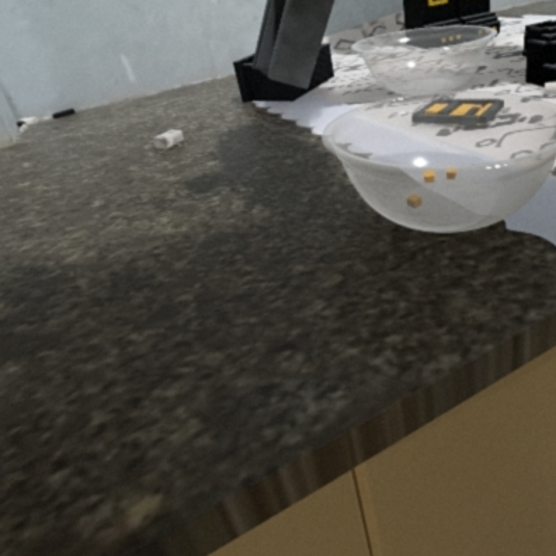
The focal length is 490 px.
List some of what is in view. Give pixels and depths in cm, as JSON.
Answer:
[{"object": "clear bowl", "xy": [374, 146], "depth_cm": 33.6}]

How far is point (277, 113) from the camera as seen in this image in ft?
1.77

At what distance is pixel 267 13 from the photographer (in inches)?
11.19

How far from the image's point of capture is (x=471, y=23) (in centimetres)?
64.9

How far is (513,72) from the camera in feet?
1.66

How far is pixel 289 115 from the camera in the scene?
1.714 feet

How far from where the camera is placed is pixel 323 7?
0.26 m

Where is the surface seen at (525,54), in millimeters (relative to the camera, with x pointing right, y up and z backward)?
(262, 234, -453)

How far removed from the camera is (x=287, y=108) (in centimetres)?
54.6

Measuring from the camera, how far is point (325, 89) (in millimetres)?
586

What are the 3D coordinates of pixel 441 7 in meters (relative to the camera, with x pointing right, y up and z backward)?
(0.244, 0.400, -0.649)
